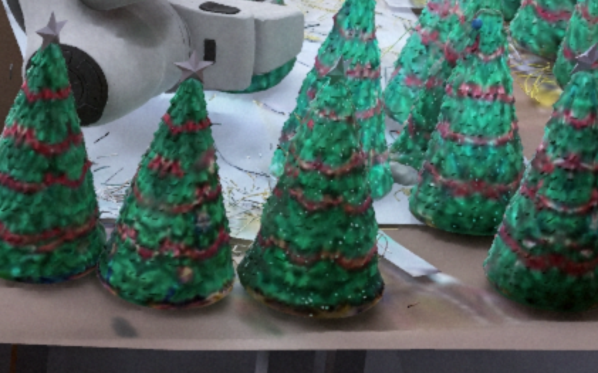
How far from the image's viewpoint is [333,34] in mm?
2651

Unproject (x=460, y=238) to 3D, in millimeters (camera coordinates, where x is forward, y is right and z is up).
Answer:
(2643, 128, -42)

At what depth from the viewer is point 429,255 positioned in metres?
2.606

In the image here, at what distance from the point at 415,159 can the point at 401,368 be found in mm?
1382

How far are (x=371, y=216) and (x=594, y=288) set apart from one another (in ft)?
0.610

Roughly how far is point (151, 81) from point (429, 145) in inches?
9.12

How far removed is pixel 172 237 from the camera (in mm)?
2440

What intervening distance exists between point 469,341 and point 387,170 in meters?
0.254

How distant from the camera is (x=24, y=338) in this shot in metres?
2.391

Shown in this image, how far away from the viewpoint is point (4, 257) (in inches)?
96.95

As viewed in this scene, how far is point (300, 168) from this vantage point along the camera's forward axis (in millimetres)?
2446

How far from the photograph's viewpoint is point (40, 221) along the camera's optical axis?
8.019 ft

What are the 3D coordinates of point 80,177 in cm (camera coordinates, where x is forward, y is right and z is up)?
(245.0, -16.1, 0.6)

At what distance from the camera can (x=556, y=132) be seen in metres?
2.507

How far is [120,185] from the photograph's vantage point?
103.56 inches

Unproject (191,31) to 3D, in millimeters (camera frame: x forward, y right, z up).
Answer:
(2653, -86, 123)
